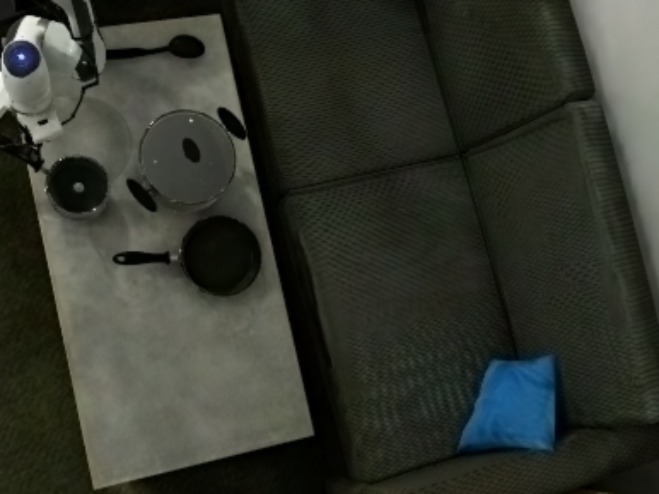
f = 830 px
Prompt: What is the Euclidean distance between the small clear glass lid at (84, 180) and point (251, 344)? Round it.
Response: Going straight from the small clear glass lid at (84, 180) to point (251, 344) covers 0.6 meters.

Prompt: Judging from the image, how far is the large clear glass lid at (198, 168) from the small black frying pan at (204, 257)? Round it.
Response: The large clear glass lid at (198, 168) and the small black frying pan at (204, 257) are 0.2 meters apart.

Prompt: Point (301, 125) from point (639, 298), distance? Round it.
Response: The segment joining point (301, 125) and point (639, 298) has a length of 1.0 meters.

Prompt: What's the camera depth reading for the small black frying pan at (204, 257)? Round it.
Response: The camera's distance to the small black frying pan at (204, 257) comes out to 2.1 meters.

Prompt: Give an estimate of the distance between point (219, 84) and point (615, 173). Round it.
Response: Measured point to point, point (219, 84) and point (615, 173) are 1.0 meters apart.

